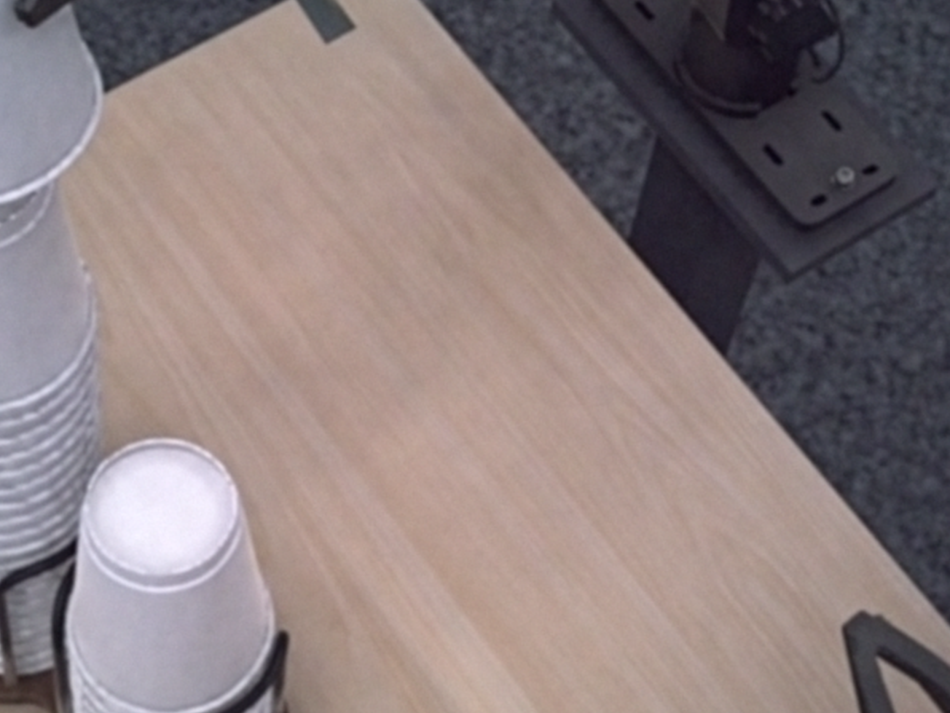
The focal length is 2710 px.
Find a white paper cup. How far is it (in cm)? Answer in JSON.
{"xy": [149, 587], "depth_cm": 104.7}
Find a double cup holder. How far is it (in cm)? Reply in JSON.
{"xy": [43, 685], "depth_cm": 125.9}
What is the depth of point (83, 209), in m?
1.406
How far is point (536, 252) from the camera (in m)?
1.412
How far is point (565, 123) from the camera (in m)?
2.328
